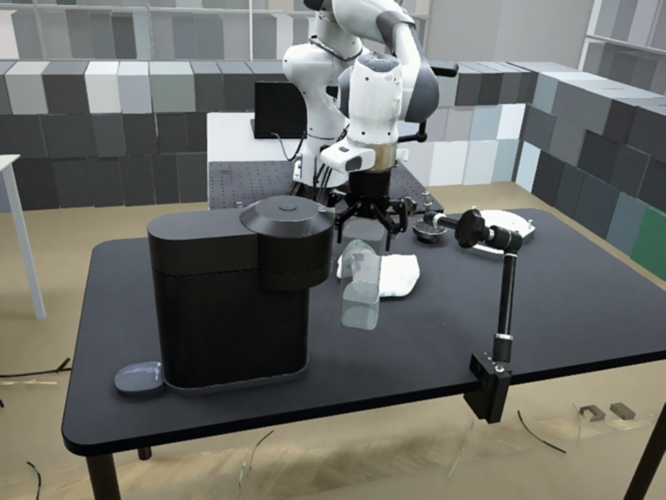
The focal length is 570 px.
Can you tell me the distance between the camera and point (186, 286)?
863 mm

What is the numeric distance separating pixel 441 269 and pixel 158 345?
2.244 feet

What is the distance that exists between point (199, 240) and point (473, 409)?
0.594 meters

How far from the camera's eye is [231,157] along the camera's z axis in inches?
81.28

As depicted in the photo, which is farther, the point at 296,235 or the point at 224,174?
the point at 224,174

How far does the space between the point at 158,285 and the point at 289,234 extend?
0.710ft

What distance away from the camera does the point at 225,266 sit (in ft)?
2.841

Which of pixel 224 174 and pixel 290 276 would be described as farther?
pixel 224 174

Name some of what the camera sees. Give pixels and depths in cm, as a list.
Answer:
- black coffee machine [244, 270]: 87.9 cm

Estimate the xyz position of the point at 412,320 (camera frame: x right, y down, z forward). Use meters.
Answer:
(0.165, 0.147, 1.191)

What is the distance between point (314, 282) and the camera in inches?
35.49

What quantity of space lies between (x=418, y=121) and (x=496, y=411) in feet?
1.772

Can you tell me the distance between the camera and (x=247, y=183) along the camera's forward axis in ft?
5.933

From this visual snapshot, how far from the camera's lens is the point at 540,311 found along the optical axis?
1248mm

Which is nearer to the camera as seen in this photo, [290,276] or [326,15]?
[290,276]

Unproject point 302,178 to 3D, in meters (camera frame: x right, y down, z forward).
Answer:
(-0.092, -0.214, 1.712)

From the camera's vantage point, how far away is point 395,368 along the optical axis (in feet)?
3.451

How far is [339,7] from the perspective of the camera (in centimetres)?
111.0
